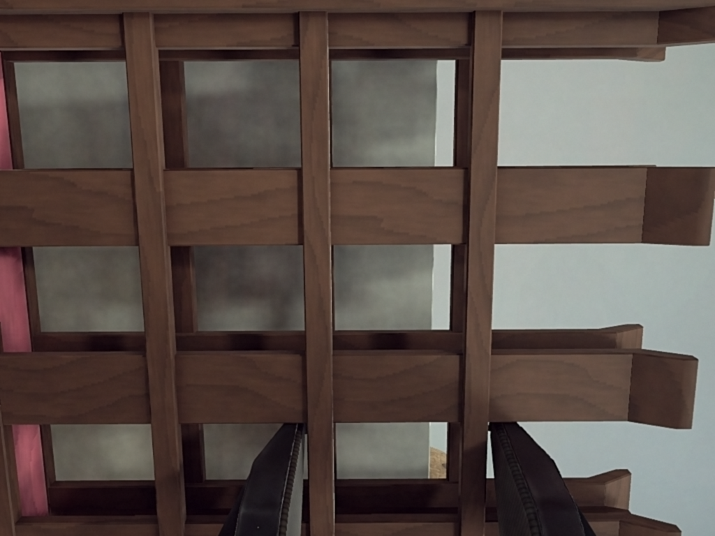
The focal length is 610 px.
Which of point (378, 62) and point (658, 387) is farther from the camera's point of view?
point (378, 62)

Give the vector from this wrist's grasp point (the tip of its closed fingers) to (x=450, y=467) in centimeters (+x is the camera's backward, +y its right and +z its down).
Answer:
(-0.9, 1.4, 1.1)

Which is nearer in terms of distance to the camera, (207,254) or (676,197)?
(676,197)

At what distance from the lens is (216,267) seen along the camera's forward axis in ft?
0.563

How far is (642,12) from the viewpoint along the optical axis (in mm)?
106

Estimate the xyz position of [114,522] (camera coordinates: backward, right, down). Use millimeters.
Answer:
(-123, -49, 51)

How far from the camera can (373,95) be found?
0.159 m

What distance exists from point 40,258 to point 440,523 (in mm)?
132

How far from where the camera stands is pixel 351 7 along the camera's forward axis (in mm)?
102

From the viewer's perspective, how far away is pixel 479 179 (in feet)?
0.360

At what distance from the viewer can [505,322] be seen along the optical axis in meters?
0.649

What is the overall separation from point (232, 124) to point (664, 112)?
0.556 meters

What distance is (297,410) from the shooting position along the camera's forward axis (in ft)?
0.390

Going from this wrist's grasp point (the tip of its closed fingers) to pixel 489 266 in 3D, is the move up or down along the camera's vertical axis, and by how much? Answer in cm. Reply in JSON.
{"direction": "up", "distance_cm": 3.3}

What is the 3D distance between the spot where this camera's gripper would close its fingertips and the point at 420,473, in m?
0.056

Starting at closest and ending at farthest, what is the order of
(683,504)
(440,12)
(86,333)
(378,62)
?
(440,12)
(86,333)
(378,62)
(683,504)

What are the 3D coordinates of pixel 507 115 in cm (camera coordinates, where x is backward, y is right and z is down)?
(-61.2, 14.9, -15.2)

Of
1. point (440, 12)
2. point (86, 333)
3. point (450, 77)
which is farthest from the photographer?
point (450, 77)

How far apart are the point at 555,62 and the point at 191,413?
0.577 m

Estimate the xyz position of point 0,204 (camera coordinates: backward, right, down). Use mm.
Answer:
(-112, -65, -12)

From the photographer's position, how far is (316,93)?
0.107m

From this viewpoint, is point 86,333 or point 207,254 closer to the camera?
point 86,333

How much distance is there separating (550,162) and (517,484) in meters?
0.556

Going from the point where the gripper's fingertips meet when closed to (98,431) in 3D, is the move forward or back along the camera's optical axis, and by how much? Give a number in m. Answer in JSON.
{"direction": "forward", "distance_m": 0.057}

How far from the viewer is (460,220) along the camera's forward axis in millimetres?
112

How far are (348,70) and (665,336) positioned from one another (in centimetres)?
58.5

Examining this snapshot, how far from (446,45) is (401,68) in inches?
2.02
